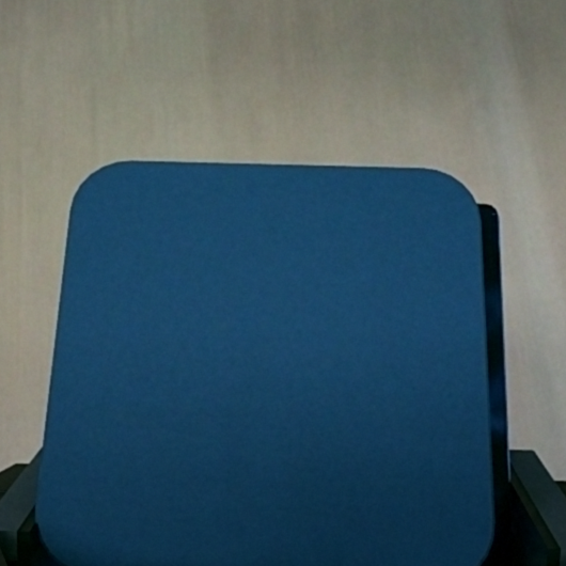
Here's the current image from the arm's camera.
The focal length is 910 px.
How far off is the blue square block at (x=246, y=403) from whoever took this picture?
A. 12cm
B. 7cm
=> A. 12cm
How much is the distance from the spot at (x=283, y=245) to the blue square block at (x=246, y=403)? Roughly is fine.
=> 2cm
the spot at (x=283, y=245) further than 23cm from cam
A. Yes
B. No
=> B. No
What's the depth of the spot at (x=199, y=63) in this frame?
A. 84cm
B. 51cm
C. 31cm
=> C. 31cm
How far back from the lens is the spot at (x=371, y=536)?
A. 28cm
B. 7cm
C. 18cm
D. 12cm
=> D. 12cm
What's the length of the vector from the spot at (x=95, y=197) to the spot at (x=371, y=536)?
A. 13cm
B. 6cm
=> B. 6cm
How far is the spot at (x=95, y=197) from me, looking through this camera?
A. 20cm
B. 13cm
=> B. 13cm
